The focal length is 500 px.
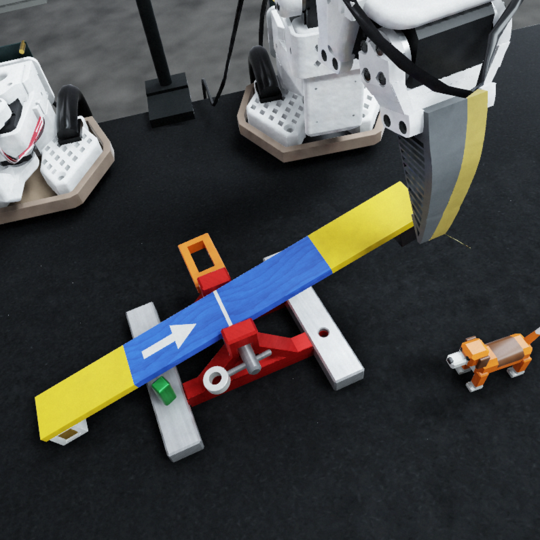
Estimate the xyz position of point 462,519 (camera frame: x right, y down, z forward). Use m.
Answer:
(0.085, 0.111, 0.231)

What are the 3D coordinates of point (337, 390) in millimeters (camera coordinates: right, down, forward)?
(36, 65, 273)

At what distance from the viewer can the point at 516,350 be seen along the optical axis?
0.830 ft

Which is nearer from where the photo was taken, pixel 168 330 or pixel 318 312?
pixel 168 330

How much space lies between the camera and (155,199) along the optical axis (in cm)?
38.1

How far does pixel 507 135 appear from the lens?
0.39 meters

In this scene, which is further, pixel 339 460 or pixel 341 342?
pixel 341 342

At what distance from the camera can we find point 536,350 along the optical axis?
278mm

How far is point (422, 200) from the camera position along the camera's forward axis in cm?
20.6

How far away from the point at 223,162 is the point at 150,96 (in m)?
0.12

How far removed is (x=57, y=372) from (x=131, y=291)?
6.8cm

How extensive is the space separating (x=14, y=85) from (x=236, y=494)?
314 mm

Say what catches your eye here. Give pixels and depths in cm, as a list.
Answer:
- ring pin (223, 384): 24.2 cm
- dog (519, 351): 25.3 cm
- plank (113, 375): 25.8 cm
- orange-handled rod (207, 244): 29.4 cm
- bar (335, 350): 27.5 cm

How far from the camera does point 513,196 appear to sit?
0.35 meters

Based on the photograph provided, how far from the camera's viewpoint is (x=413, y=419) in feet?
0.85

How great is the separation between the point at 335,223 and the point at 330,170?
12.9 centimetres

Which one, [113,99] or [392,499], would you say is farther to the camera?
[113,99]

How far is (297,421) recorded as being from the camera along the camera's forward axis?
26.4cm
